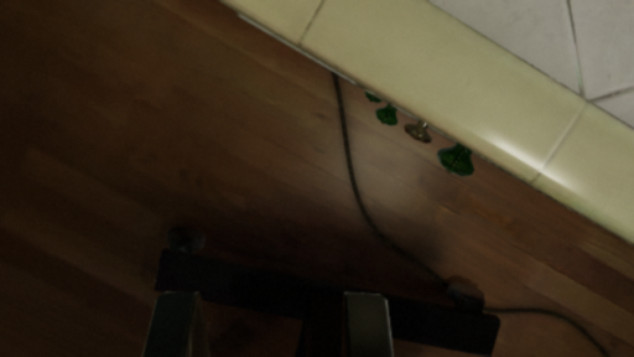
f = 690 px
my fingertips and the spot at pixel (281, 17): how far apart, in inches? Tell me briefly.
About 10.9 inches straight-line.
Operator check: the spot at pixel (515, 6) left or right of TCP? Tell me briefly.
Easy: right.
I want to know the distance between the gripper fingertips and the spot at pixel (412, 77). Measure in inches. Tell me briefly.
11.0 inches.
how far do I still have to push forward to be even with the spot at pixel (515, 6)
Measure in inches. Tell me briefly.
10.9 inches in the pointing direction.
